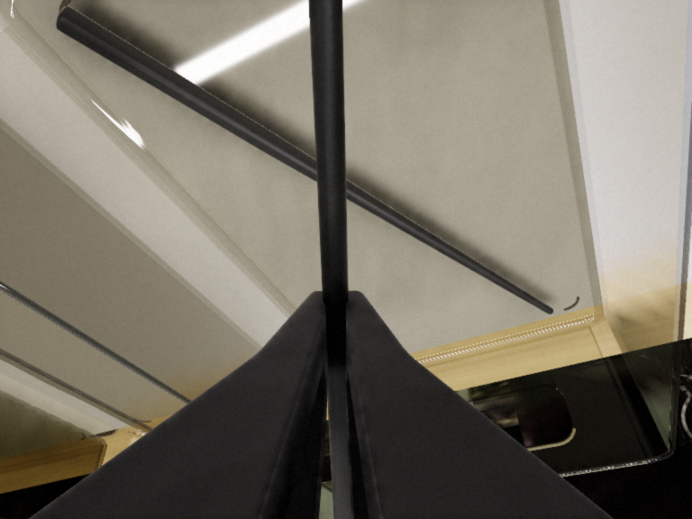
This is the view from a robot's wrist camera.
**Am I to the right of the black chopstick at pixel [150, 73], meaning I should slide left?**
yep

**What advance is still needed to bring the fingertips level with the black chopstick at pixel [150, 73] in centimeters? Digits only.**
7.6

